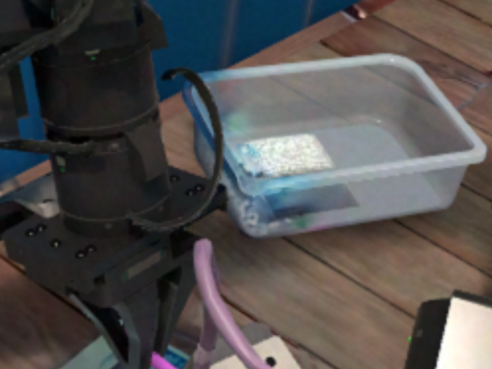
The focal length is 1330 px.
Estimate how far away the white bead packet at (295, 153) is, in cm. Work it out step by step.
Actual size ~ 6.5 cm
Edge pixels: (245, 161), (324, 149)
Size in pixels = sqrt((324 - 245)**2 + (161 - 149)**2) = 80 px
Depth = focal length * actual size / size in pixels = 1330 * 6.5 / 80 = 108.1 cm
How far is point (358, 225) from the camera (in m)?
1.027
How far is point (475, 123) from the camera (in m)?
1.170
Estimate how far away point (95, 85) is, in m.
0.621
